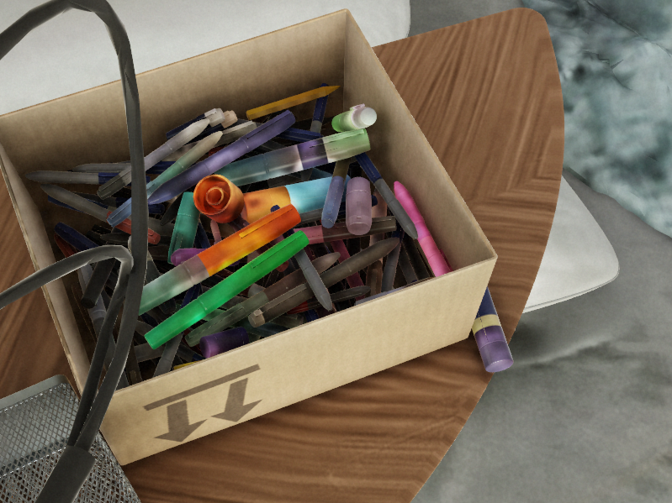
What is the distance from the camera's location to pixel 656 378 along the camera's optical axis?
1.106 meters

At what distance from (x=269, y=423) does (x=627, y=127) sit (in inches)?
33.73

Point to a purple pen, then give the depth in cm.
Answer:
(272, 128), 60.9 cm

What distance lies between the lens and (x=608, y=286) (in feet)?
3.846

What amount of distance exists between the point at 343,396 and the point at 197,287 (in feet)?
0.377

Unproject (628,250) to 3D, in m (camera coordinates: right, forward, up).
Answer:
(0.369, 1.197, 0.001)

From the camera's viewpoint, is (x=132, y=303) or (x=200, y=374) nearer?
(x=132, y=303)

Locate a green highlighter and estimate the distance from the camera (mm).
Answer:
(171, 325), 531 mm

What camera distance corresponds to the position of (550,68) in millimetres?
717

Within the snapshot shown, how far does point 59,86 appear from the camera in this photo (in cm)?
102.1

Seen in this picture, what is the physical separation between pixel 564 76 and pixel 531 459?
0.543m

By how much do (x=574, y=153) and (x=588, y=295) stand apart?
0.209m

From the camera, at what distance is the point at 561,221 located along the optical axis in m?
1.098

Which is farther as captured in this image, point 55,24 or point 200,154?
point 55,24

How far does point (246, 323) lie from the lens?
0.564m

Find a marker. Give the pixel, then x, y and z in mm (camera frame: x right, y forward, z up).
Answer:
(271, 162), at (-41, 599, 57)

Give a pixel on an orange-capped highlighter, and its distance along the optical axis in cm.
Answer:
[270, 223], 55.6 cm

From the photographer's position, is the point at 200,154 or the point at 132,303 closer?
the point at 132,303

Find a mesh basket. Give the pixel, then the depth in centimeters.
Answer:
[44,426], 49.6 centimeters

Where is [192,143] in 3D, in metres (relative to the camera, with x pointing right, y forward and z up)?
(-0.093, 0.605, 0.070)

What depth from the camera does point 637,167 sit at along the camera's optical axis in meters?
1.243

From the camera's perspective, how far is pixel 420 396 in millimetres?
585
